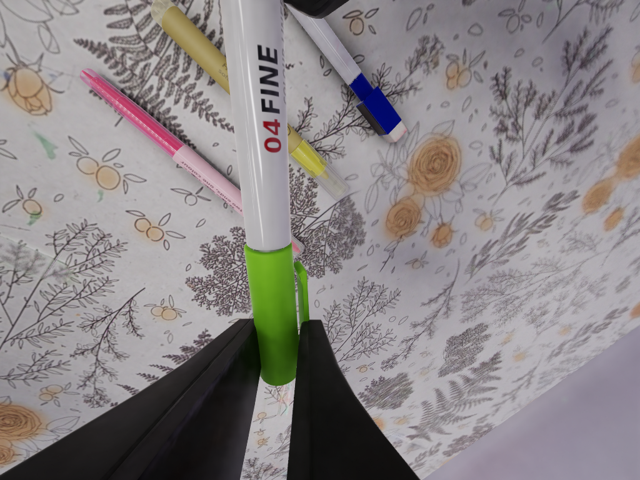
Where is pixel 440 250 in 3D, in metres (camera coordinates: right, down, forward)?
(0.098, 0.008, 0.184)

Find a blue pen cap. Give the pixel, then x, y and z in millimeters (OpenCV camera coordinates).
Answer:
(375, 110), at (30, -70, 123)

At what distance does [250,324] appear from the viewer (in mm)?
60

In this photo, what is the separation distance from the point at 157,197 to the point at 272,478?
0.33 meters

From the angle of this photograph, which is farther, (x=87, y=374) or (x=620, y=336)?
(x=620, y=336)

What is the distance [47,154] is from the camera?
116 mm

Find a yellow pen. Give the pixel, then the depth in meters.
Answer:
(175, 25), 0.098 meters

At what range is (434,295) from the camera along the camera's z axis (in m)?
0.20

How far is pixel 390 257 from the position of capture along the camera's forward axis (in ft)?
0.58

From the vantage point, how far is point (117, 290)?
148mm

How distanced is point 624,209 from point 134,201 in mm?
389

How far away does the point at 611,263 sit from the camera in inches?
9.00

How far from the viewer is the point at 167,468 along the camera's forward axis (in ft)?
0.09

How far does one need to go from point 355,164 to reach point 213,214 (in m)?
0.10

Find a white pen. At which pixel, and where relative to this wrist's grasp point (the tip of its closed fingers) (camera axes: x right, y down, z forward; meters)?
(265, 26), offset (0.002, -0.072, -0.032)

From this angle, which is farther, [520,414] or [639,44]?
[520,414]

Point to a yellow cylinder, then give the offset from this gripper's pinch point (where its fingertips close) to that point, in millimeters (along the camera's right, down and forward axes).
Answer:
(339, 189), offset (22, -68, 69)

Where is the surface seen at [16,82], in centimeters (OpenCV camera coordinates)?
(-14.0, -7.2, 10.4)

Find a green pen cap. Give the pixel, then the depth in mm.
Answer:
[275,333], 57 mm

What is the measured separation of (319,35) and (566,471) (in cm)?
51.8

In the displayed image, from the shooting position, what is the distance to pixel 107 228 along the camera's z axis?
0.13 m

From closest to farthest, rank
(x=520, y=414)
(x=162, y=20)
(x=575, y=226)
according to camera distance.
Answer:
(x=162, y=20) → (x=575, y=226) → (x=520, y=414)
